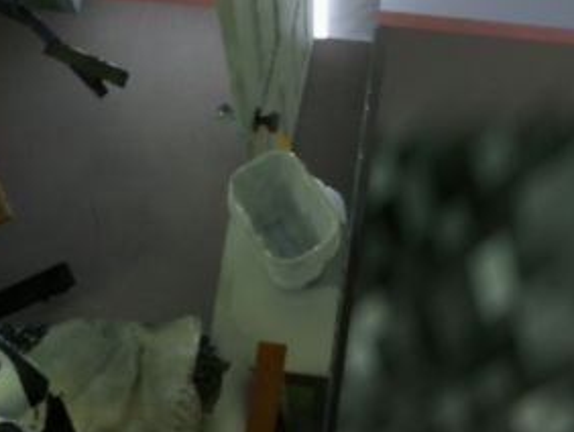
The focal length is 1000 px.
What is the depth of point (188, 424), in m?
2.275
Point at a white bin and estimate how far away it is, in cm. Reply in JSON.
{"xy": [265, 219], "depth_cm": 249.0}
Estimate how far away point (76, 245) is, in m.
3.262
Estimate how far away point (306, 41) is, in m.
3.264
